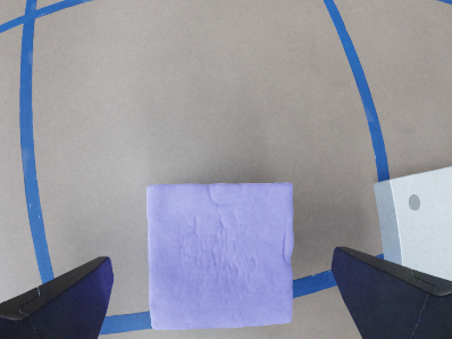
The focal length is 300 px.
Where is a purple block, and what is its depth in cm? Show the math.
Position in the image: (201, 269)
Opposite edges: (219, 183), (221, 327)
Apparent span = √((221 − 219)² + (327 − 183)²) = 144 px
Real span ≈ 5.9 cm
Distance from the camera = focal length × real span / apparent span = 300 × 5.9 / 144 = 12.3 cm
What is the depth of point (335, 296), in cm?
17.8
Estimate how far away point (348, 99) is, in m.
0.183
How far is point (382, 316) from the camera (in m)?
0.074
